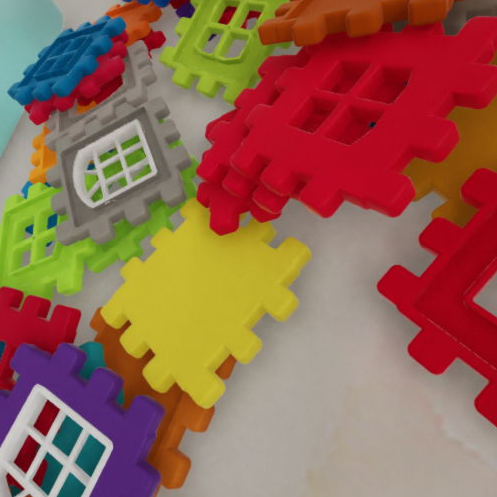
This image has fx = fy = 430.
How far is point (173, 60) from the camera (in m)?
0.181
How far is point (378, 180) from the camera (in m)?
0.085
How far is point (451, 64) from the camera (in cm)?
9.0
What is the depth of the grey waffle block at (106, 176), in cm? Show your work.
True span: about 5.5 cm
Edge pixels: (50, 206), (179, 138)
Span in the image = sqrt((179 - 50)^2 + (206 - 138)^2) = 146 px
Distance from the camera = focal length * true span / span in the image = 430 * 5.5 / 146 = 16.2 cm
